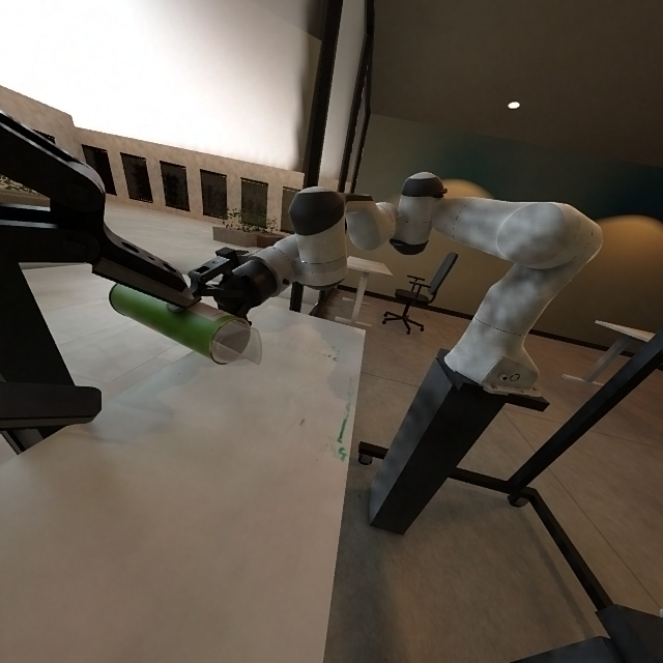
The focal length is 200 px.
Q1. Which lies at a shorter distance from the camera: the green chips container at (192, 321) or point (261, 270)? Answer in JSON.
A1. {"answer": "green chips container at (192, 321)"}

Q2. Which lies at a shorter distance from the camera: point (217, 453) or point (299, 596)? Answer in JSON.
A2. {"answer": "point (299, 596)"}

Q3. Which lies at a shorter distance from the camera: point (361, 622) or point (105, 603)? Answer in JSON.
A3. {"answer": "point (105, 603)"}

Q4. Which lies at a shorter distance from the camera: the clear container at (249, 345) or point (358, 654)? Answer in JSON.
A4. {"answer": "clear container at (249, 345)"}

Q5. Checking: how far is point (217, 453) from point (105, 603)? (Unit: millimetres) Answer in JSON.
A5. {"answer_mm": 135}

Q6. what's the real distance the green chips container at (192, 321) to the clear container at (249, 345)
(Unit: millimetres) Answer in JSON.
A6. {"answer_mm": 75}

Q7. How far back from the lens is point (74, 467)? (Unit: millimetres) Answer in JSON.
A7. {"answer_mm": 247}

